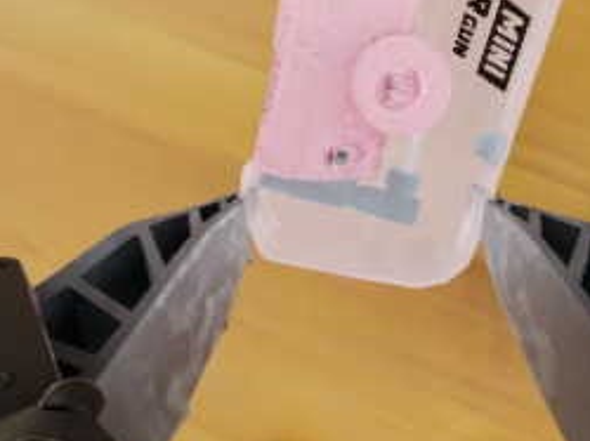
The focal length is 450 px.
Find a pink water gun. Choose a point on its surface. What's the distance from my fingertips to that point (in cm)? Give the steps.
Where the fingertips would meet: at (364, 212), depth: about 12.6 cm
Pink water gun: at (444, 31), depth: about 9.3 cm
Ahead = object depth - fingertip depth = 9.3 - 12.6 = -3.3 cm
Right of the fingertips: about 1.6 cm
Down from the fingertips: about -4.1 cm
Total distance = sqrt(ahead^2 + right^2 + down^2) = sqrt((-3.3)^2 + 1.6^2 + (-4.1)^2) = 5.5 cm
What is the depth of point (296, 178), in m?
0.101
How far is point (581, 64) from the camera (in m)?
0.206
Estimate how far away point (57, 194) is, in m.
0.251
